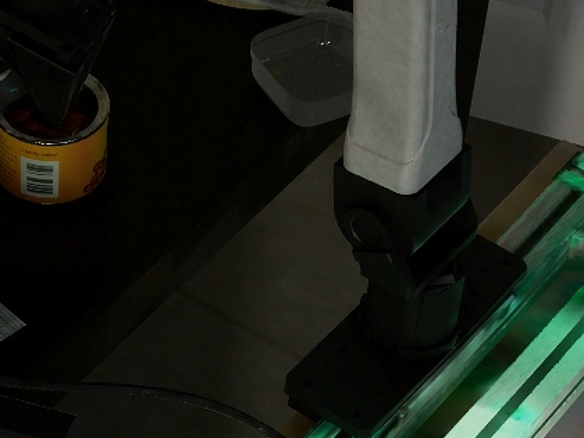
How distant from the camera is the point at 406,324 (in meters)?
1.59

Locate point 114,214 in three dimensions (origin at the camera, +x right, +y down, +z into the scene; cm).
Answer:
(-12.8, -0.3, 175.0)

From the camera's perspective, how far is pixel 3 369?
5.373 feet

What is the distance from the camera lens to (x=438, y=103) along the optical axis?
149.2 cm

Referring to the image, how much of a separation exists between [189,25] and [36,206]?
9.28 inches

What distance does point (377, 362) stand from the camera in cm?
160.4

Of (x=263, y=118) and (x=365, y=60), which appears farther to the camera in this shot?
(x=263, y=118)

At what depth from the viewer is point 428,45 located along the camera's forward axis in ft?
4.77

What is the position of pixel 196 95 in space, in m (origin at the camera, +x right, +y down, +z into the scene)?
(-0.073, -0.094, 1.849)

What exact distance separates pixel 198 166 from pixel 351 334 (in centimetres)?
23.6

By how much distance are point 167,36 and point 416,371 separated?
0.42 metres

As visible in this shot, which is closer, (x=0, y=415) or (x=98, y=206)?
(x=0, y=415)

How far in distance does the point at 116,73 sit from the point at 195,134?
9.0 cm

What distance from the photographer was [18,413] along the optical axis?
1.01 m

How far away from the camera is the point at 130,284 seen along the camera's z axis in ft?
5.64

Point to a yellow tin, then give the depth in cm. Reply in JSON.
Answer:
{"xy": [70, 171], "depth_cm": 173.2}

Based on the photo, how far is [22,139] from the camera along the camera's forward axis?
1.71m

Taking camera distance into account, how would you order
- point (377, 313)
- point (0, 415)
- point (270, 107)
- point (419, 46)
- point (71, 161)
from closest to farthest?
1. point (0, 415)
2. point (419, 46)
3. point (377, 313)
4. point (71, 161)
5. point (270, 107)
